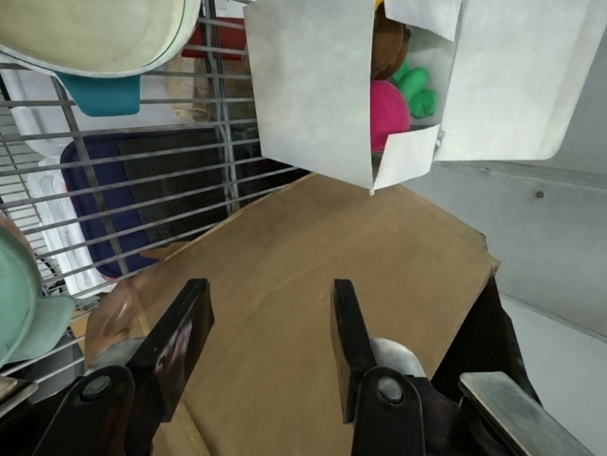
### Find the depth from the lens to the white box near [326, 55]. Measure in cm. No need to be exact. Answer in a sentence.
The camera is separated from the white box near [326, 55] by 16 centimeters.

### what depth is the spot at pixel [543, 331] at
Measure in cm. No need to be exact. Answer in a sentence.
The distance between the lens and the spot at pixel [543, 331] is 79 centimeters.

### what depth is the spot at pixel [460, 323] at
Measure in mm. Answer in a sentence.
The range from the camera to the spot at pixel [460, 323] is 207 millimeters.

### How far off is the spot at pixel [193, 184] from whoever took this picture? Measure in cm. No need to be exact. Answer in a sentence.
Seen from the camera, the spot at pixel [193, 184] lies at a depth of 59 centimeters.

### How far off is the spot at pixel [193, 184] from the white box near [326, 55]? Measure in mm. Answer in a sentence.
In the real scene, the white box near [326, 55] and the spot at pixel [193, 184] are separated by 514 millimeters, point to point.

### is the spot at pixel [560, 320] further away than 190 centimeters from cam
No.

